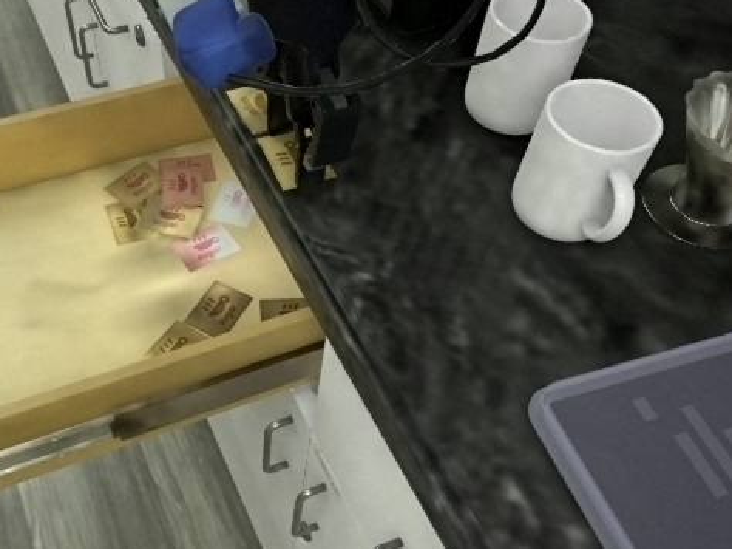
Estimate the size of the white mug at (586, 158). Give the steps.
Actual size ≈ 11.4 cm
Opposite edges: (557, 239), (615, 82)
Apparent size = √((615 − 557)² + (239 − 82)²) = 167 px
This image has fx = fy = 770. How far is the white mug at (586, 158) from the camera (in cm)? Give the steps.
Depth = focal length × actual size / apparent size = 770 × 11.4 / 167 = 52.6 cm
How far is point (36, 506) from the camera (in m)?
1.377
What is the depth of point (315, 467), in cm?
74.7
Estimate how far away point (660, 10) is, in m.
0.747
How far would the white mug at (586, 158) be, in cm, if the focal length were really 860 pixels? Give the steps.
Depth = focal length × actual size / apparent size = 860 × 11.4 / 167 = 58.7 cm
